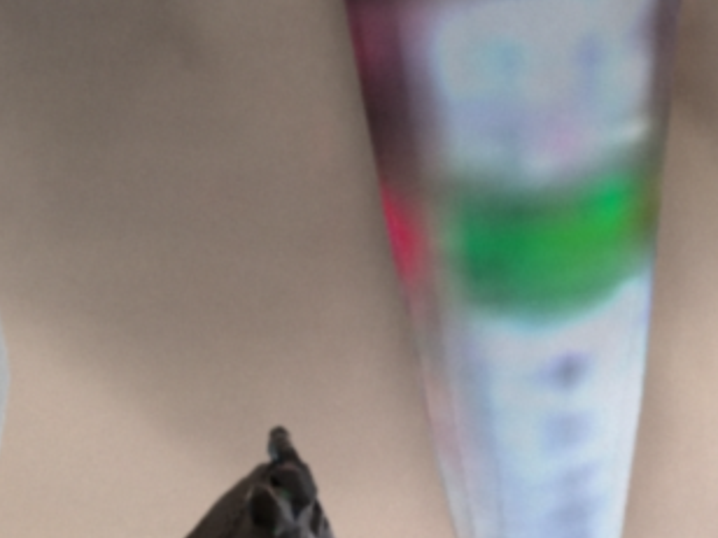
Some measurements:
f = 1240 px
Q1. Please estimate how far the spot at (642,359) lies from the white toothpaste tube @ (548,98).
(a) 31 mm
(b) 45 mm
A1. a

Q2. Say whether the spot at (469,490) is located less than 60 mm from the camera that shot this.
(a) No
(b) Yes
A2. a

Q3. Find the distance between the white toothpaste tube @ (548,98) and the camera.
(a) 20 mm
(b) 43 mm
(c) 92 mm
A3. c

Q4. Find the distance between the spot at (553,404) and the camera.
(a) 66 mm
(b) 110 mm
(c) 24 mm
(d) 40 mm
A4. b

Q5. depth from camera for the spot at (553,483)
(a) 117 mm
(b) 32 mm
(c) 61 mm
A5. a

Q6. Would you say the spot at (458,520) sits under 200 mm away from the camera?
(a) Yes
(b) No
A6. a

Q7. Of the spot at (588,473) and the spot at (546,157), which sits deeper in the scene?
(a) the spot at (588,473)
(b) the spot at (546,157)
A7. a

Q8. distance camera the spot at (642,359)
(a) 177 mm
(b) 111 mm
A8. b

